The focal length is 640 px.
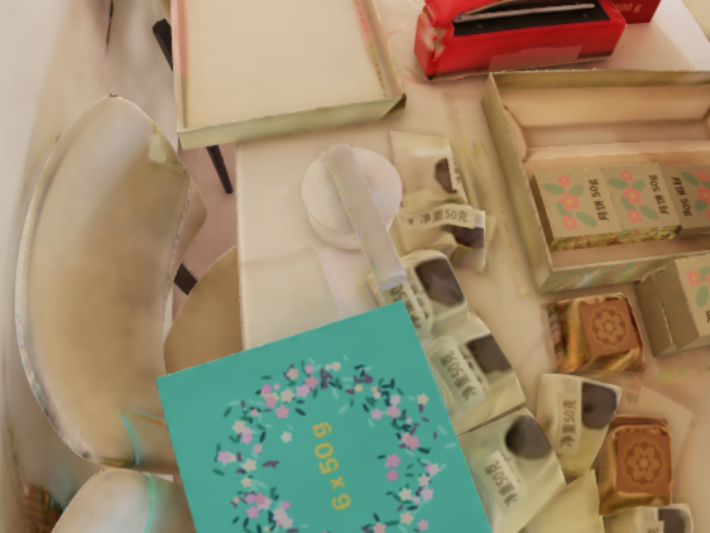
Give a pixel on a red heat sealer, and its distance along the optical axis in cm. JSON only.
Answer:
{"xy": [566, 30], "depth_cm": 79.3}

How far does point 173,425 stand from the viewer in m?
0.570

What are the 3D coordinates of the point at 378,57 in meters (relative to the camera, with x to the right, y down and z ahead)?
(0.035, -0.289, 0.854)

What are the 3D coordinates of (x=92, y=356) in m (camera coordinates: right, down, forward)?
(-0.286, 0.098, 0.653)

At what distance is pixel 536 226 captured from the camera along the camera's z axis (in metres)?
0.690

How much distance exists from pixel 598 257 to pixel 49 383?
2.002ft

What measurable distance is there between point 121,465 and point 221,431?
12.1cm

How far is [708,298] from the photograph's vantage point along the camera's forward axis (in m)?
0.607

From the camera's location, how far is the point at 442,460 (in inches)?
22.21

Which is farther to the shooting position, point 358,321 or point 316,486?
point 358,321

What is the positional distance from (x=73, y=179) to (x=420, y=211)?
0.406 m

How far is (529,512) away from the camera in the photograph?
1.958 feet

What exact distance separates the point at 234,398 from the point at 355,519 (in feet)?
0.525

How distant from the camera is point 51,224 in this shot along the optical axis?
0.661 m

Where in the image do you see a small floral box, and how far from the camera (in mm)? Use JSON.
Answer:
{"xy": [697, 192], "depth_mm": 718}

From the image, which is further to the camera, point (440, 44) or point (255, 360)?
point (440, 44)

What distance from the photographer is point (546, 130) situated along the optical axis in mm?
804

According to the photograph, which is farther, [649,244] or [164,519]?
[649,244]

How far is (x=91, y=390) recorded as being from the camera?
2.000 ft
